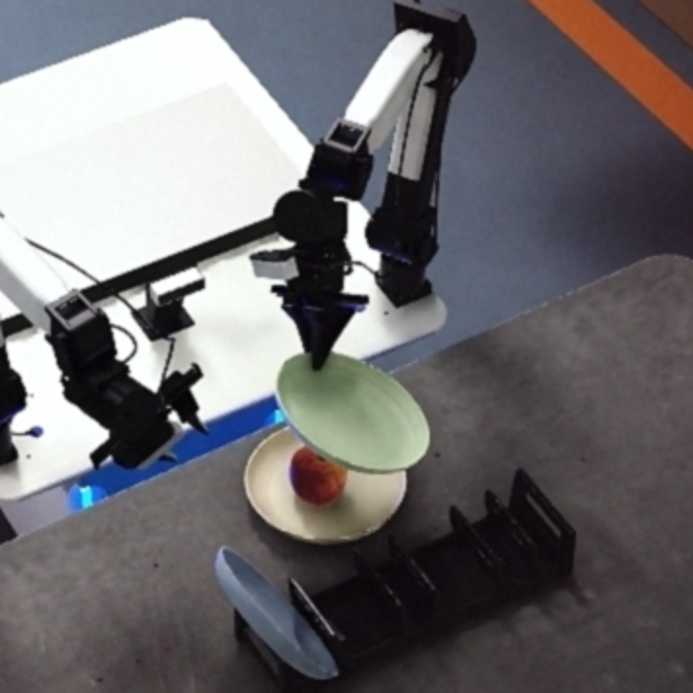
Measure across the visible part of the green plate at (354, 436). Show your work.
True size: about 19.4 cm
Edge pixels: (277, 376), (425, 450)
Size in pixels = sqrt((425 - 277)^2 + (450 - 376)^2) = 165 px
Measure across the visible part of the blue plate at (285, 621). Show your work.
True size: about 18.8 cm
Edge pixels: (217, 554), (328, 679)
Size in pixels = sqrt((328 - 217)^2 + (679 - 554)^2) = 167 px
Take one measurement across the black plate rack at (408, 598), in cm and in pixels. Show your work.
True size: about 40.4 cm
Edge pixels: (257, 659), (560, 514)
Size in pixels = sqrt((560 - 257)^2 + (659 - 514)^2) = 336 px
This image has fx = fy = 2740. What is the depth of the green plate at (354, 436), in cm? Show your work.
Depth = focal length * true size / size in pixels = 2740 * 19.4 / 165 = 322.2 cm
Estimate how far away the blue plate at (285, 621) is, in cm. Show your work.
Depth = focal length * true size / size in pixels = 2740 * 18.8 / 167 = 308.5 cm
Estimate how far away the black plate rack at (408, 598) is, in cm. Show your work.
Depth = focal length * true size / size in pixels = 2740 * 40.4 / 336 = 329.5 cm
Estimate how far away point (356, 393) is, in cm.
327.1
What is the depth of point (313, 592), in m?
3.271
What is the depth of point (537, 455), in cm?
340.1
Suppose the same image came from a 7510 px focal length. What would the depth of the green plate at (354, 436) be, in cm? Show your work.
Depth = focal length * true size / size in pixels = 7510 * 19.4 / 165 = 883.0 cm
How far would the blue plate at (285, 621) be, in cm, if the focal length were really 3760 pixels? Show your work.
Depth = focal length * true size / size in pixels = 3760 * 18.8 / 167 = 423.3 cm
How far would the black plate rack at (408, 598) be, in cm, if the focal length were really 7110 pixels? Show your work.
Depth = focal length * true size / size in pixels = 7110 * 40.4 / 336 = 854.9 cm
